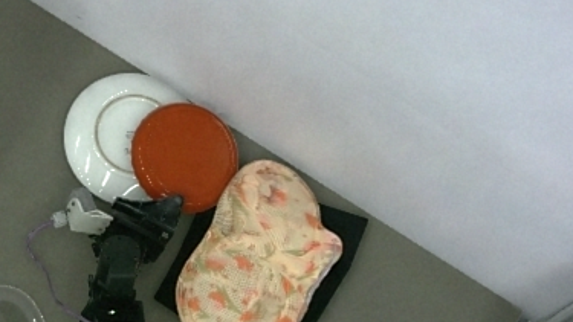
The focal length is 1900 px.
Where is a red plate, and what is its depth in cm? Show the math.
Pixel: (196, 167)
Endpoints: (134, 131), (232, 179)
Size in the image = √((232 − 134)² + (179 − 131)²) = 109 px
Physical size ≈ 16.7 cm
Depth = focal length × physical size / size in the image = 1900 × 16.7 / 109 = 291.1 cm
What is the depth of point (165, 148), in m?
2.870
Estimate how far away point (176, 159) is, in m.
2.872
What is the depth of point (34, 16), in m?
2.947
